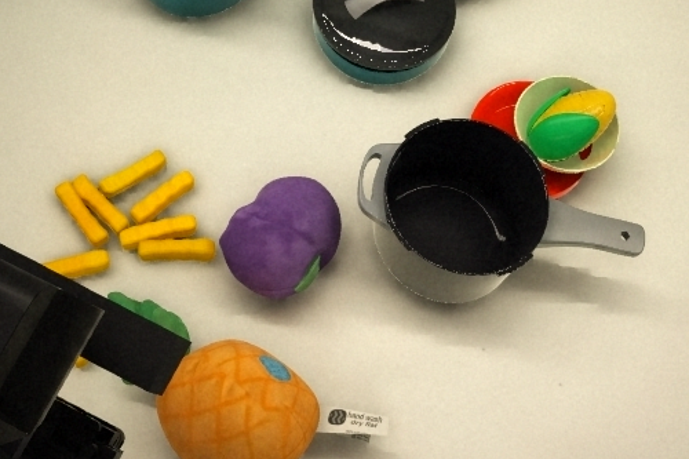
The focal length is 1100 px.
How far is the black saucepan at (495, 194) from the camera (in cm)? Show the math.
True size: about 11.0 cm
Edge pixels: (475, 120), (515, 269)
Apparent size = sqrt((515 - 475)^2 + (269 - 120)^2) = 154 px
Depth = focal length * true size / apparent size = 1100 * 11.0 / 154 = 78.6 cm
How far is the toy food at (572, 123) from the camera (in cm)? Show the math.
True size: about 4.5 cm
Edge pixels: (552, 96), (589, 146)
Apparent size = sqrt((589 - 552)^2 + (146 - 96)^2) = 62 px
Depth = focal length * true size / apparent size = 1100 * 4.5 / 62 = 79.8 cm
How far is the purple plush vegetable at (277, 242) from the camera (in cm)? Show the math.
True size: about 8.5 cm
Edge pixels: (239, 281), (329, 191)
Apparent size = sqrt((329 - 239)^2 + (281 - 191)^2) = 127 px
Depth = focal length * true size / apparent size = 1100 * 8.5 / 127 = 73.6 cm
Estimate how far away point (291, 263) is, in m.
0.729
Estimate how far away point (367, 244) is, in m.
0.799
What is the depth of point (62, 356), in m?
0.389
